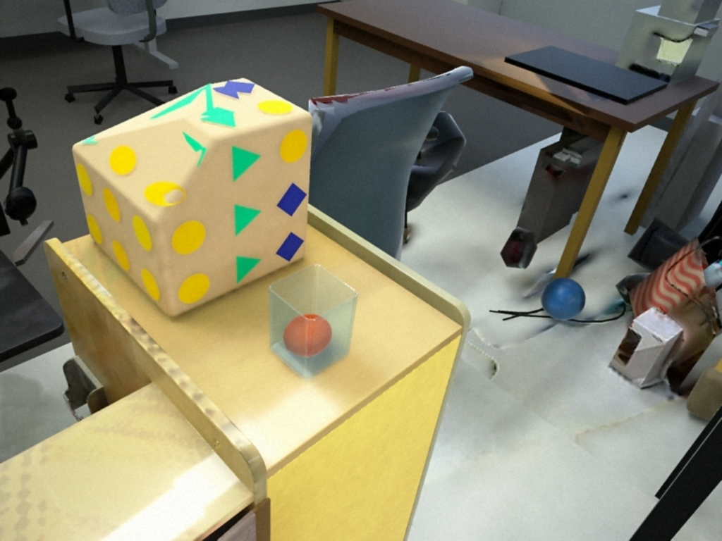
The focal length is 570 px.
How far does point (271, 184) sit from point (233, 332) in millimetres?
150

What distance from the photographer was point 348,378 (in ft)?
1.723

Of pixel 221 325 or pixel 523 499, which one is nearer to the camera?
pixel 221 325

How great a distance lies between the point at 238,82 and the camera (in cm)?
59.9

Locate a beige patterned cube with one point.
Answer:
(190,168)

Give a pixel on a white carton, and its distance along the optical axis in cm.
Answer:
[661, 337], 183.5 cm

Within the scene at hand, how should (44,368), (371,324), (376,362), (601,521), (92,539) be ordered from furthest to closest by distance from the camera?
(44,368) > (601,521) > (371,324) > (376,362) > (92,539)

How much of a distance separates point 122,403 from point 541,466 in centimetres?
144.5

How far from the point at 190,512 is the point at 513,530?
1.288m

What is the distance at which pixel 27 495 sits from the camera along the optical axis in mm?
429

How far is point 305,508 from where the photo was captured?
531 millimetres

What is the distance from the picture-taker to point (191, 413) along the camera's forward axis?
48.1cm

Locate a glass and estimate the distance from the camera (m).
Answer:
(328, 296), 0.540 m

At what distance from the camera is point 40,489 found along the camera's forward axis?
434mm

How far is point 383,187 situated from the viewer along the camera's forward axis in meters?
1.268

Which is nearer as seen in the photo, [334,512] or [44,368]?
[334,512]

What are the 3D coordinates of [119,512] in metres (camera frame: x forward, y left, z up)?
(0.425, 0.181, -0.181)

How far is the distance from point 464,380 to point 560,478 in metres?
0.420

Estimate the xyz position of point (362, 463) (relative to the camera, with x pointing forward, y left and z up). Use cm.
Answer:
(58.1, -0.2, -19.8)

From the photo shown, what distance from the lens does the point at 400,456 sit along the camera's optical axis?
2.152 ft
